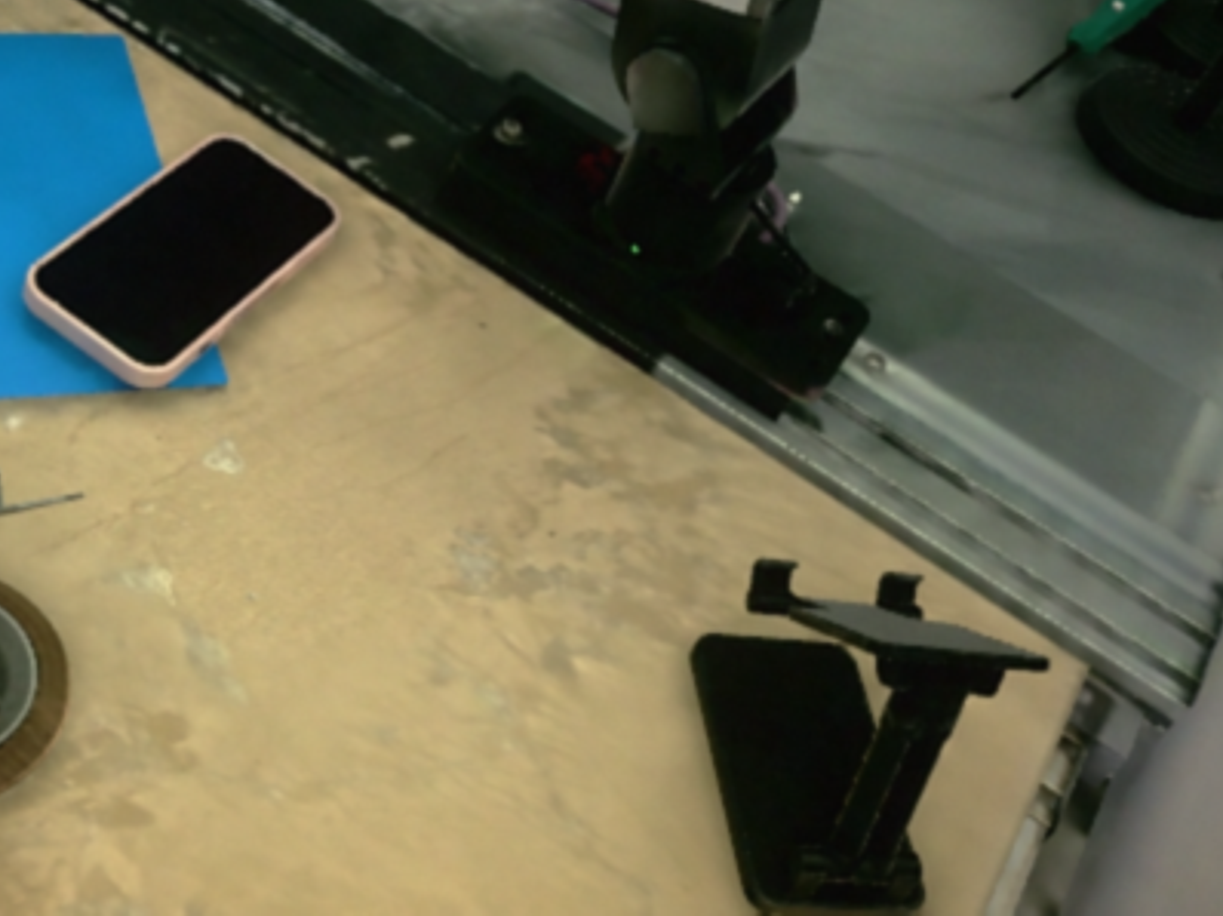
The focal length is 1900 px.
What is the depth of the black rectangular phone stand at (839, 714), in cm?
73.0
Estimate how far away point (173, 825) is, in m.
0.65
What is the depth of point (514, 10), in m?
1.01
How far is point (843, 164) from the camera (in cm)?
99.7
